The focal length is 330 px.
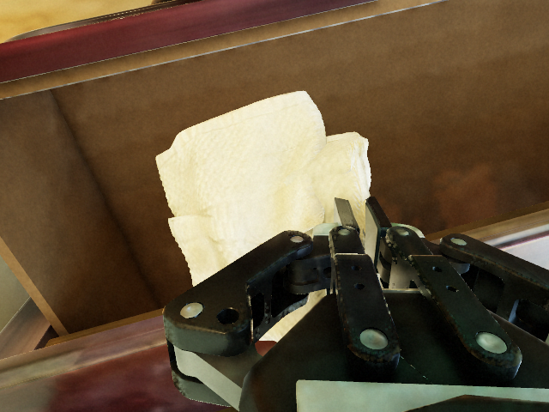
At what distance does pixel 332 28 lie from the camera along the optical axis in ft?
1.200

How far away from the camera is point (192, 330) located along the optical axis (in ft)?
0.266

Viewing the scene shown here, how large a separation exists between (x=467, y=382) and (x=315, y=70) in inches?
14.58

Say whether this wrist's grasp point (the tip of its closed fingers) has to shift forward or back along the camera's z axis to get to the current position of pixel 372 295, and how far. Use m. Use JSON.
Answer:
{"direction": "back", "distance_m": 0.086}

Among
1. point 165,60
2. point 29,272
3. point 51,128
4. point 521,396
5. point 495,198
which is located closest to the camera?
point 521,396

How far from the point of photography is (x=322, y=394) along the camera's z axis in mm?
62

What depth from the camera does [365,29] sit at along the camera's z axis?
371mm

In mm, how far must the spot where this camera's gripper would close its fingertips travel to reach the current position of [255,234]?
53

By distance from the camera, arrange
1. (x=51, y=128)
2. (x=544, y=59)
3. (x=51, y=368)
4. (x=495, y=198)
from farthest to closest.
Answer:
(x=495, y=198) > (x=544, y=59) > (x=51, y=128) > (x=51, y=368)

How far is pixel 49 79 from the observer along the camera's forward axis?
206mm

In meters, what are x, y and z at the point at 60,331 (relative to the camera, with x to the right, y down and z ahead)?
(-0.180, 0.106, 0.286)

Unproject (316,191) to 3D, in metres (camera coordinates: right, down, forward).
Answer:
(0.022, -0.007, 0.170)

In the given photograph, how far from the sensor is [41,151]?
1.034ft

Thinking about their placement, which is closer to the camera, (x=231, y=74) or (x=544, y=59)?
(x=231, y=74)

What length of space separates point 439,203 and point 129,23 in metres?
0.454

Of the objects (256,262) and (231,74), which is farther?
(231,74)

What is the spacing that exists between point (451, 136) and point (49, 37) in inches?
17.57

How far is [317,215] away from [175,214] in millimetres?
110

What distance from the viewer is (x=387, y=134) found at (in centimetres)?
42.8

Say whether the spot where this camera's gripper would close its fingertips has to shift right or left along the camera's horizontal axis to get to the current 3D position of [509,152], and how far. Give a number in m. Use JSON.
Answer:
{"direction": "right", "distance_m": 0.301}

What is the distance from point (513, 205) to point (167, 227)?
52.4 cm

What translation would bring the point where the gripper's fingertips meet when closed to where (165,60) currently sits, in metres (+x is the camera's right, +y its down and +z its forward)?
(-0.109, -0.096, 0.040)

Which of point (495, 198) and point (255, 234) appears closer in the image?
point (255, 234)

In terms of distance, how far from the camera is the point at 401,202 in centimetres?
47.5

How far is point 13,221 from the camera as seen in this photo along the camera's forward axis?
0.259 metres

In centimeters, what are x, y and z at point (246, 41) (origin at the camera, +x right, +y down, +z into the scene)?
(-1.8, -10.5, 21.1)

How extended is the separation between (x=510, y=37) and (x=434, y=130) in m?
0.137
